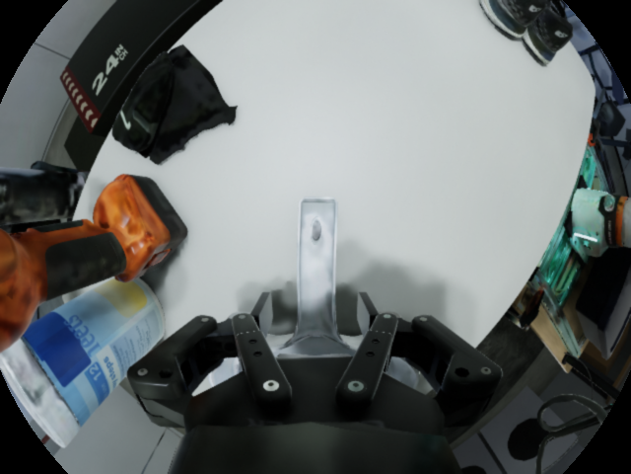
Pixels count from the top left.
Prompt: what depth is the flat black cloth @ column 192, row 112 at
[a] 100 mm
[b] 145 mm
[c] 209 mm
[d] 70 mm
Response: c

Prompt: Work out how much farther the glossy black fabric @ column 141, row 113 lies from the camera than the orange cordless drill @ column 72, row 258 does.
[a] 80 mm
[b] 45 mm
Response: a

Prompt: Depth of point column 252, row 376 from the viewer?
[a] 93 mm
[b] 64 mm
[c] 44 mm
Response: b

Prompt: In this picture, how far from the camera is point column 372, row 98?
[a] 395 mm
[b] 217 mm
Response: b

Prompt: what depth is point column 360, row 295 at
[a] 600 mm
[b] 148 mm
[c] 376 mm
[d] 236 mm
Response: b

Prompt: Which is nearer to the camera, would you say: point column 150, row 355 or point column 475, row 103?
[a] point column 150, row 355
[b] point column 475, row 103
Response: a

Prompt: How far away from the viewer does point column 544, row 158 sit?
[a] 225 mm
[b] 121 mm
Response: a

